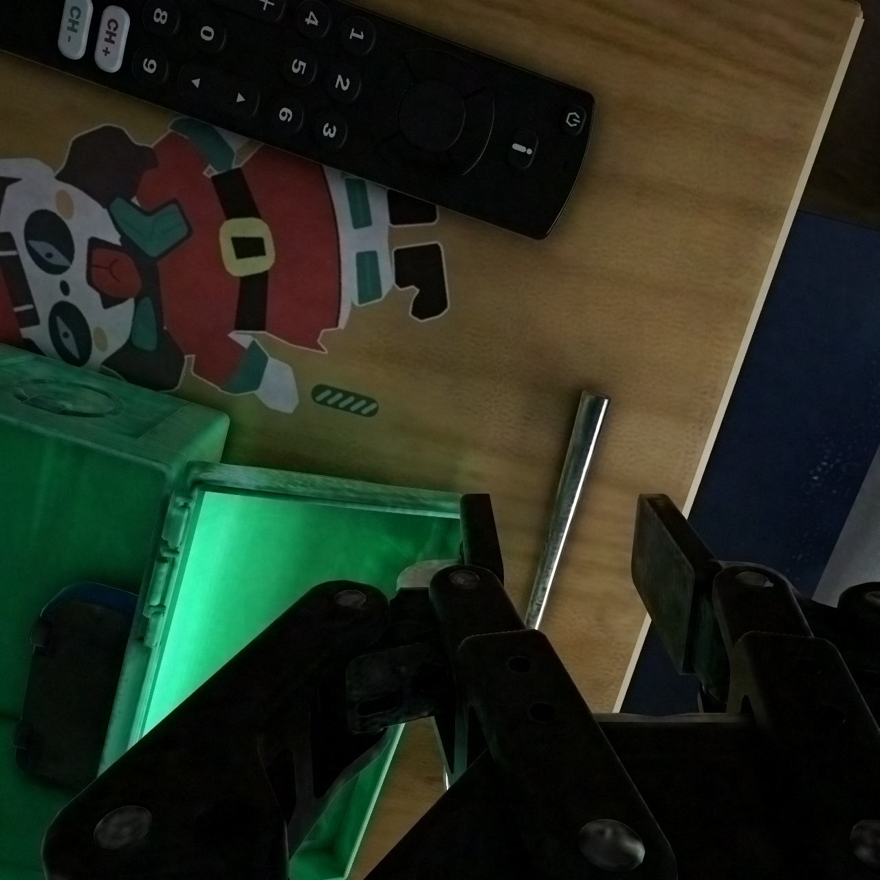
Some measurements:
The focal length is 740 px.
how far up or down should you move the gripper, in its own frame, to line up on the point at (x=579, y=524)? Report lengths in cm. The up/down offset of the point at (x=579, y=524) from the tool axis, in the gripper's frame, is 2.5 centimetres down.
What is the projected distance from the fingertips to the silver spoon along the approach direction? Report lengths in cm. Looks like 4.9 centimetres.
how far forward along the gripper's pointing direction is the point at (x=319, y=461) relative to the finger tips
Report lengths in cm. 5.8 centimetres or so.
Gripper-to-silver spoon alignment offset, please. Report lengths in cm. Jog 1.6 centimetres to the right and 1.8 centimetres up.
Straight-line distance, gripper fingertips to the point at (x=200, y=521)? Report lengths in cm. About 9.8 centimetres from the point at (x=200, y=521).
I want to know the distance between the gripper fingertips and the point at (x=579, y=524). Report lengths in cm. roughly 6.4 centimetres
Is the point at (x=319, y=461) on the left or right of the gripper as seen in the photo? Pretty sure it's left.
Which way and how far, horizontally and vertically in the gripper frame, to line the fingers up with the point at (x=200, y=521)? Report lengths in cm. The in-plane displacement from the gripper axis to the point at (x=200, y=521) amounts to 9.2 centimetres to the left and 1.1 centimetres down.
